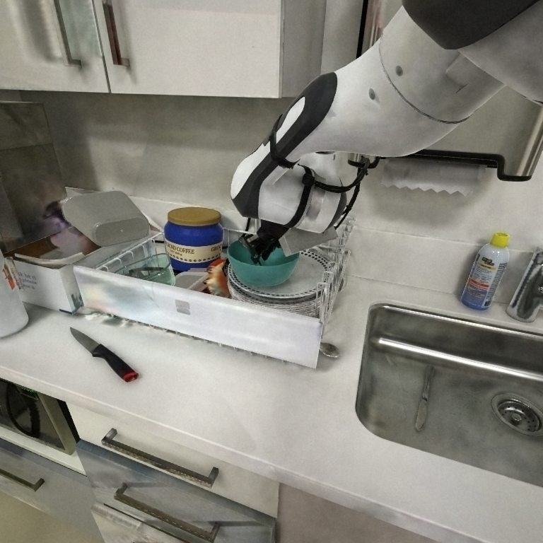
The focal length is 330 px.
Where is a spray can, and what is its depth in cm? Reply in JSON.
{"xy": [497, 263], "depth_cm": 77.1}
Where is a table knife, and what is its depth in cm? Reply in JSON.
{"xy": [423, 415], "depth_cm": 71.6}
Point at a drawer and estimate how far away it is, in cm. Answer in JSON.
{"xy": [203, 514], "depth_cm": 64.7}
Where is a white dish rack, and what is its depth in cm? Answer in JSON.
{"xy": [254, 329], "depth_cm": 61.3}
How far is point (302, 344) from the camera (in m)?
0.590
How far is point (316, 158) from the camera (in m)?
0.506
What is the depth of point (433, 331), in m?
0.856
